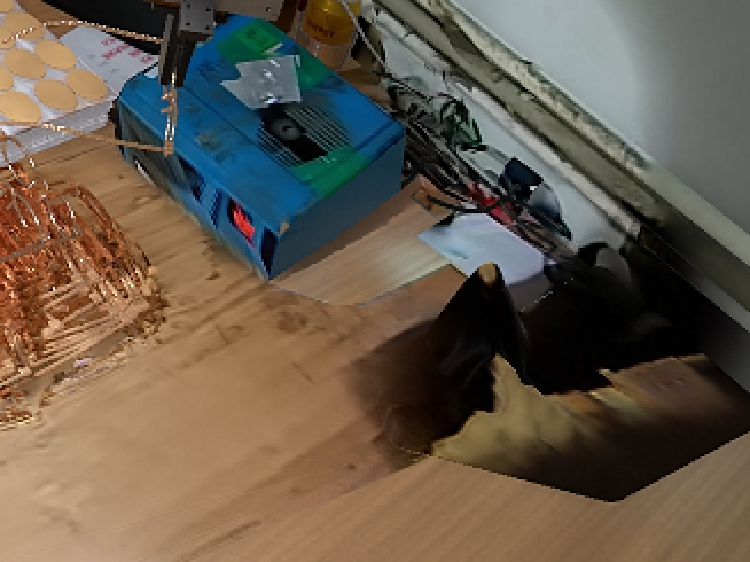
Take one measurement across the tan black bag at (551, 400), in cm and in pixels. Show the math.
True span ≈ 26.9 cm
Endpoints: (445, 306), (648, 485)
Apparent span = √((648 - 445)² + (485 - 306)²) = 271 px
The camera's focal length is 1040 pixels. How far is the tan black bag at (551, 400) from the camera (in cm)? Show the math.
Distance from the camera = focal length × true span / apparent span = 1040 × 26.9 / 271 = 103.2 cm
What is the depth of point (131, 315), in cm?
93.5
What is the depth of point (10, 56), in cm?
108.2
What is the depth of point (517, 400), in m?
1.036
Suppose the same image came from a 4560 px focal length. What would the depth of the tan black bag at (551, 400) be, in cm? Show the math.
Distance from the camera = focal length × true span / apparent span = 4560 × 26.9 / 271 = 452.6 cm
